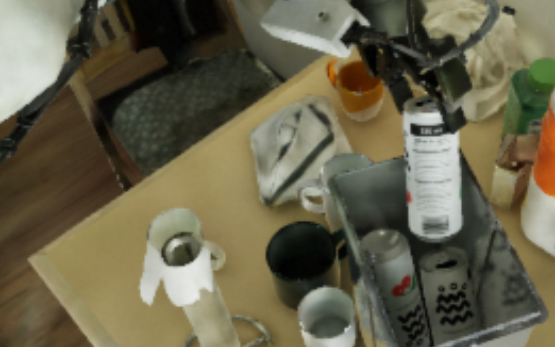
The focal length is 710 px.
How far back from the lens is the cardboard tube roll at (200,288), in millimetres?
821
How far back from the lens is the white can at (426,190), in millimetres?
719
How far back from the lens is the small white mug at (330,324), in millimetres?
1037
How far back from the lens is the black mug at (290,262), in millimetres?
1107
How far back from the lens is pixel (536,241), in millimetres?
1059
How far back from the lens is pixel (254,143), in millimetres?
1244
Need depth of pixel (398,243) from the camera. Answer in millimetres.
759
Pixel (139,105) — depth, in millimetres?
1780
